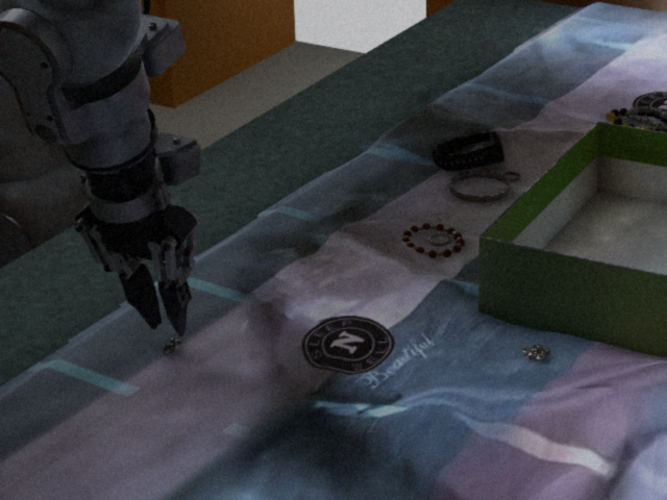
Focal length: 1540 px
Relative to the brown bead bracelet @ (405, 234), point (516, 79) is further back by 0.35 m.
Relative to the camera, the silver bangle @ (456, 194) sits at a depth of 1.47 m.
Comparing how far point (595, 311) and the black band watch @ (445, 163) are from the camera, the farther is the black band watch @ (445, 163).
